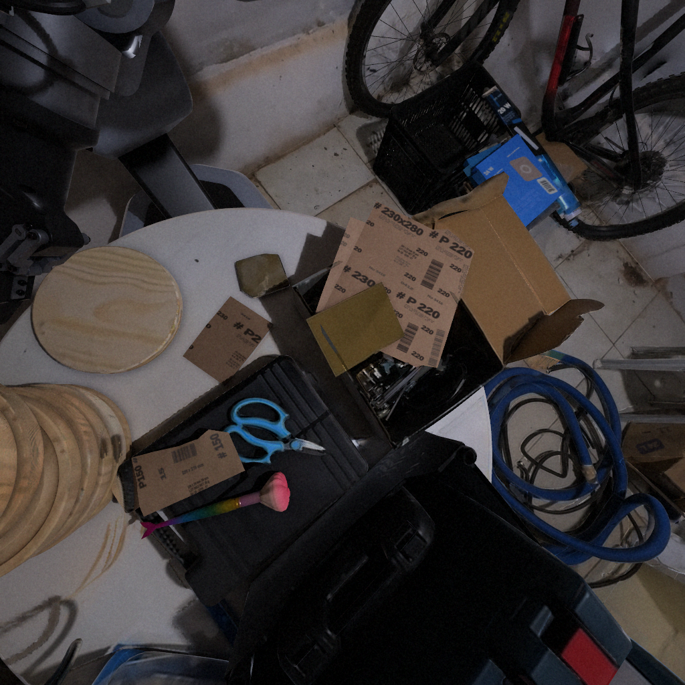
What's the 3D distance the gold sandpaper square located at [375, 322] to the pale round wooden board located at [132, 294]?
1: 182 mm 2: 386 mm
2
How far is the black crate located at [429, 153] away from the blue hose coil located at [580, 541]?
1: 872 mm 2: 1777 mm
2
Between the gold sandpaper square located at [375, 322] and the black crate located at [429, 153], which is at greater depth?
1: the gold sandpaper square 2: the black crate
2
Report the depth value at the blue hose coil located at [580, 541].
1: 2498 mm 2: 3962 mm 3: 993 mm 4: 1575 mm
3
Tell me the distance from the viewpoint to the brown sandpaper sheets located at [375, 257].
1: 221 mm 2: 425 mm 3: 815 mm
2
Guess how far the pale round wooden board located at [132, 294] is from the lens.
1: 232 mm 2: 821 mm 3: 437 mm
3
